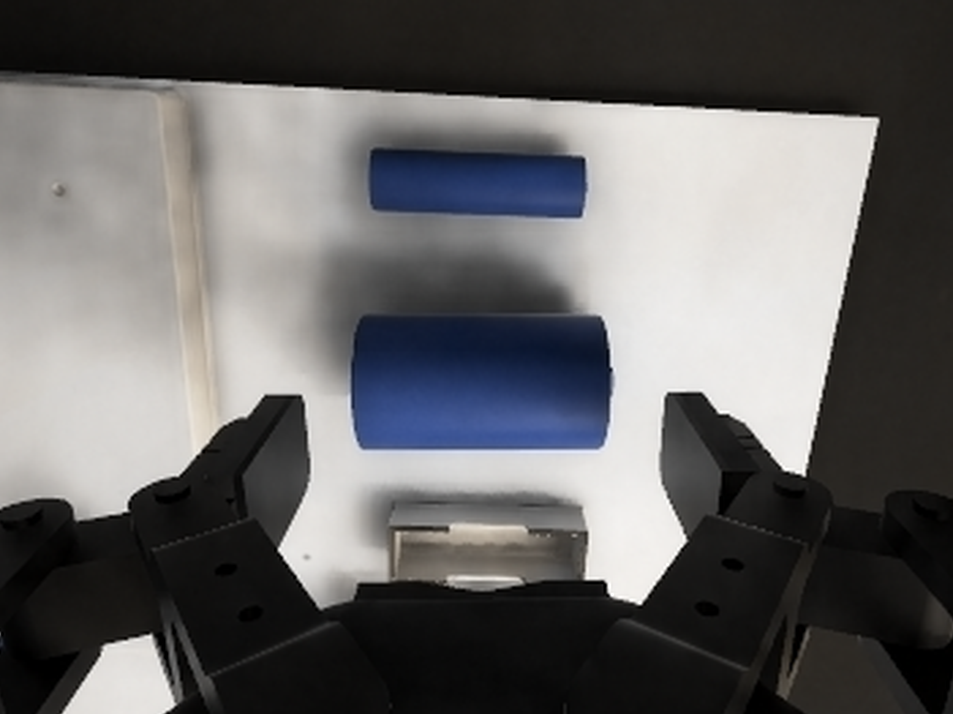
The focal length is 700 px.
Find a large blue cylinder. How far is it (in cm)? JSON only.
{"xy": [480, 391], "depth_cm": 15.6}
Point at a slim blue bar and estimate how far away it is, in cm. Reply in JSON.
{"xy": [464, 175], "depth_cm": 15.9}
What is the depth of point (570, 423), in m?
0.159
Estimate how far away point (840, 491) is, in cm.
21.2
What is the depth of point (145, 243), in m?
0.162
